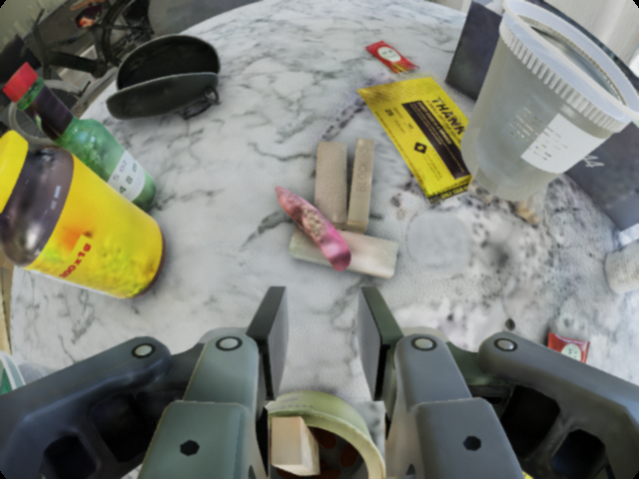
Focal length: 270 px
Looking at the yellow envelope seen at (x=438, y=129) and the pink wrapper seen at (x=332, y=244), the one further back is the yellow envelope.
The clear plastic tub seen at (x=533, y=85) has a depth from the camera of 10.1 centimetres.
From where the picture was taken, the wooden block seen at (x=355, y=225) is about 19.2 centimetres away.
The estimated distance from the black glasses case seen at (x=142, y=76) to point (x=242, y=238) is 30.4 centimetres.
